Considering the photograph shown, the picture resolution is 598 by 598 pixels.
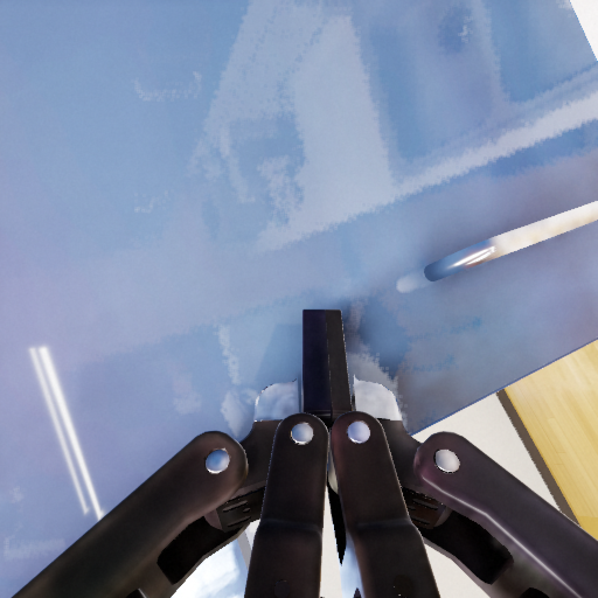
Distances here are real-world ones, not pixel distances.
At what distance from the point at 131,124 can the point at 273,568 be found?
13.3 centimetres

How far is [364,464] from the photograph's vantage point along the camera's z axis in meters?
0.085

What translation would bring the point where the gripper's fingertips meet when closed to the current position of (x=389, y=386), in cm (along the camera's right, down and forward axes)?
(2.5, 2.1, 1.3)

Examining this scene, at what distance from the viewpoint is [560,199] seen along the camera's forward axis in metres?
0.192

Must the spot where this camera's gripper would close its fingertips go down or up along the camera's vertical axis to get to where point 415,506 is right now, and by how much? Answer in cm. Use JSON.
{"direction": "down", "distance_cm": 3.5}

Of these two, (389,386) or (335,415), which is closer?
(335,415)

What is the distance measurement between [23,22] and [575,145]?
0.235 m

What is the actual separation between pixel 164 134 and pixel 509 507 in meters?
0.141

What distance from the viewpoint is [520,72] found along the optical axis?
0.201 m

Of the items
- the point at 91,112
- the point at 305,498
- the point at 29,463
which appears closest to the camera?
the point at 305,498

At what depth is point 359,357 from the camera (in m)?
0.144

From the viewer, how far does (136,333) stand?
0.124 metres

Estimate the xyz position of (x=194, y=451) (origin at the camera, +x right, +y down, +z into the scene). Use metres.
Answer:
(-0.022, 0.032, 0.087)

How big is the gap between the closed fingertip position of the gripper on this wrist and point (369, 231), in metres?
0.047

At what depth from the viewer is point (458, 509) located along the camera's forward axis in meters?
0.081

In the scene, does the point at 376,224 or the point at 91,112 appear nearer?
the point at 91,112

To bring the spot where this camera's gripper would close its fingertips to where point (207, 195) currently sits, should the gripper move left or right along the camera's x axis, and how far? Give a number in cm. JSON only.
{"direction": "left", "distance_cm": 3.8}

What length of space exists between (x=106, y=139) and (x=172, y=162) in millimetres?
21

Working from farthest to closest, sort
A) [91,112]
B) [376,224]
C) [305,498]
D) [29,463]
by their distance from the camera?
1. [376,224]
2. [91,112]
3. [29,463]
4. [305,498]

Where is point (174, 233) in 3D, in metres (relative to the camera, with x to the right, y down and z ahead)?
(-0.040, -0.021, 0.133)

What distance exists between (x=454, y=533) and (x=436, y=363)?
67 millimetres

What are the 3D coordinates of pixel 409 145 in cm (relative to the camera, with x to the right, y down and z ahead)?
(4.6, -6.3, 17.0)

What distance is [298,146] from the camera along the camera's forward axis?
0.154 m

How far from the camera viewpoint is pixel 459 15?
0.641ft

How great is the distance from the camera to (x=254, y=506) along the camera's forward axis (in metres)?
0.090

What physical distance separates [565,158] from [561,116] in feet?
0.076

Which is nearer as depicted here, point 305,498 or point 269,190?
point 305,498
